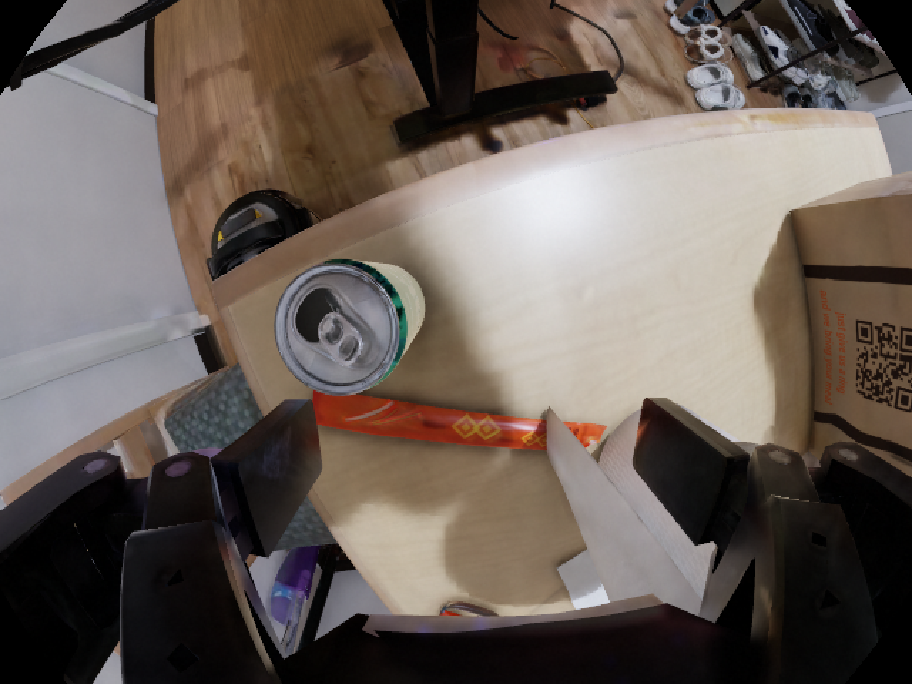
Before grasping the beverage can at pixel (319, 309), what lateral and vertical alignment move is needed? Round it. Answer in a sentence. The offset is 8 cm to the left and 2 cm up.
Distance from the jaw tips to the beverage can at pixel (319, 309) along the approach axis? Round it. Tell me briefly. About 10 cm along the axis.
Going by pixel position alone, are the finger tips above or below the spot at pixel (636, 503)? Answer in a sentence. In the photo, the finger tips are above the spot at pixel (636, 503).
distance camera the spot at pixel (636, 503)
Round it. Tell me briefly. Estimated at 19 cm.
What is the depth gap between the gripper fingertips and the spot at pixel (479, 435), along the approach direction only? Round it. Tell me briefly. Something like 13 cm.
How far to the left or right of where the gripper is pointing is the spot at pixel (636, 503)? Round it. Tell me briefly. 11 cm to the right, more or less.
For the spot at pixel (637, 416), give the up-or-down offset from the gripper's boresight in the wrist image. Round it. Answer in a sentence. I'd say 6 cm down.
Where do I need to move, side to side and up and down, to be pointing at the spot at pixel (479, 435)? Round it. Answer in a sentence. The offset is 1 cm to the right and 7 cm down.
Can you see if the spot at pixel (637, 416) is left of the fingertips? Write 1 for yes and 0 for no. 0
